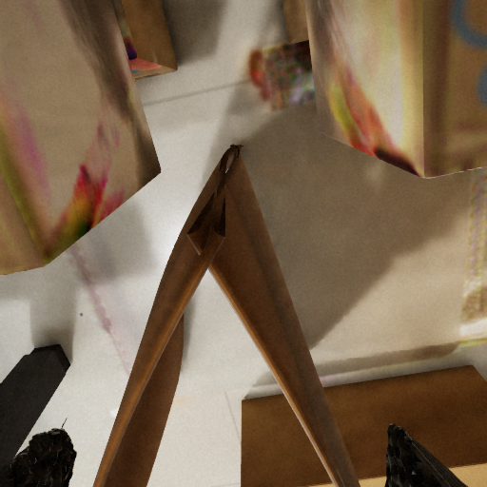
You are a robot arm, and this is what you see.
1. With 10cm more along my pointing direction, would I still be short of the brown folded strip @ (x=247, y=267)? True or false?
false
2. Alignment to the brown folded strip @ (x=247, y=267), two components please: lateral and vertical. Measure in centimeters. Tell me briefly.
0.6cm to the right and 2.4cm up, roughly.
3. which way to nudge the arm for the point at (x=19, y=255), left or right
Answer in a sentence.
Pretty sure it's left.
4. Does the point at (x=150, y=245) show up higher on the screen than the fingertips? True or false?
True.
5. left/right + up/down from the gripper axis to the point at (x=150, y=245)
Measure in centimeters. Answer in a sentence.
Go 10.7cm to the left and 8.3cm down.
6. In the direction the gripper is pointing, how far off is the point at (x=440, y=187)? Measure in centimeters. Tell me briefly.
32.3cm forward.
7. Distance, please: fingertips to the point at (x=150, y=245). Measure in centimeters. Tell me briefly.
35.2cm away.
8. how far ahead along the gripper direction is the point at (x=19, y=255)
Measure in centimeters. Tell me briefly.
Still 2.5cm.
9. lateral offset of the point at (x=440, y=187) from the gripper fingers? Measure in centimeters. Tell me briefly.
Just about 22.6cm to the right.
